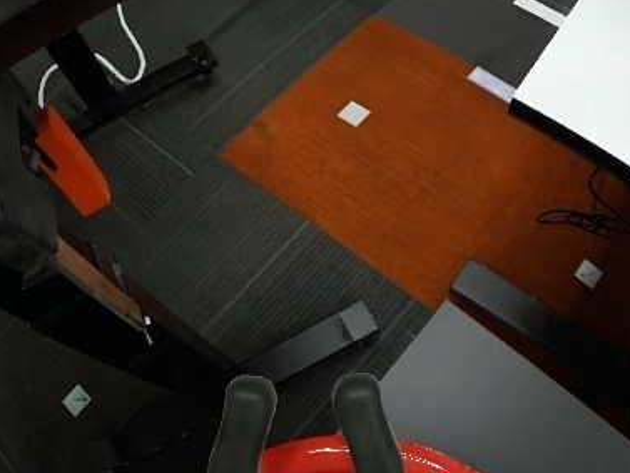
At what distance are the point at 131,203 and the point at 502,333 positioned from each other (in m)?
0.883

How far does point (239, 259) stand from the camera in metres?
1.113

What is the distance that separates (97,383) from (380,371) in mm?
594

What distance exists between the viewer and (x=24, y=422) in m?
1.002

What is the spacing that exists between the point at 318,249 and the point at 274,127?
1.130 feet

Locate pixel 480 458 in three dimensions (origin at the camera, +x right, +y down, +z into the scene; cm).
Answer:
(8.2, 10.8, 23.4)

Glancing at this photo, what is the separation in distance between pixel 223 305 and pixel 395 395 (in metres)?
0.855

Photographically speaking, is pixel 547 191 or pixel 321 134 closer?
pixel 547 191

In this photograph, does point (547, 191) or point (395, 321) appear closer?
point (395, 321)

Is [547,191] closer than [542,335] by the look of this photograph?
No

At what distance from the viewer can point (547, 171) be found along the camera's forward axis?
1.129 m

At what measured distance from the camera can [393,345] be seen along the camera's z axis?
99.9cm

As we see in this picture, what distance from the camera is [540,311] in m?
0.949

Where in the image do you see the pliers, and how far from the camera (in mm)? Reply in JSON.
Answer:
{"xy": [356, 403], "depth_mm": 117}

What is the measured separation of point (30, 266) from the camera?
7.10 inches

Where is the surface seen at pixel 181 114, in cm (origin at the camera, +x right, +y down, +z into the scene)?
(-34.3, -31.9, 131.0)

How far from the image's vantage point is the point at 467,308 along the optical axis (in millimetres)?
1014

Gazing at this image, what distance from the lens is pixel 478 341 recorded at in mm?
259
